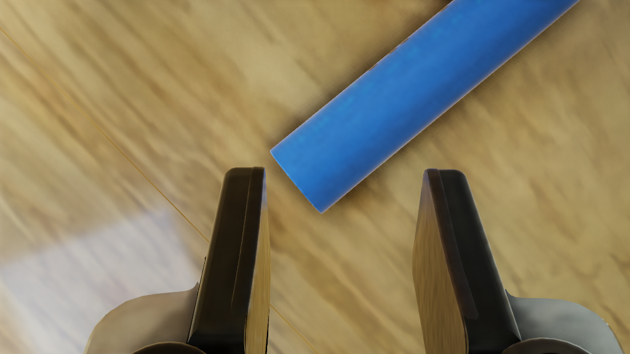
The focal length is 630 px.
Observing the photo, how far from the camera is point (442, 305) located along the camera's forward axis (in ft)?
0.28

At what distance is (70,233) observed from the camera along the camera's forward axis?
141mm

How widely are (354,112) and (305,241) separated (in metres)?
0.04

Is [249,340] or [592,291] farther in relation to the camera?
[592,291]

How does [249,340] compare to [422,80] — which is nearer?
[249,340]

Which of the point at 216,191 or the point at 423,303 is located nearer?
the point at 423,303

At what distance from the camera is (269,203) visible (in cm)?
14.7

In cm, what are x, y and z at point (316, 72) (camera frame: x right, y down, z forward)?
(0.0, -2.4, 14.3)

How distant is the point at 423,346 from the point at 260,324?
8.4 centimetres

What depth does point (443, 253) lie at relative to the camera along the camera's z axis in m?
0.08

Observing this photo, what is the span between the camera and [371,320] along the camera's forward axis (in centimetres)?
15.8

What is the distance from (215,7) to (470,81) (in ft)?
0.19

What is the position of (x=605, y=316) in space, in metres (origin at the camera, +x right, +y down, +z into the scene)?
(0.078, 0.037, 0.169)

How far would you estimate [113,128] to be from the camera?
0.453ft

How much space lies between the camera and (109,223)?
0.14 metres

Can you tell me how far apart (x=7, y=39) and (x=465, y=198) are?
0.10 metres

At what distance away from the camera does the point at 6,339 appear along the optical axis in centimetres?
14.4
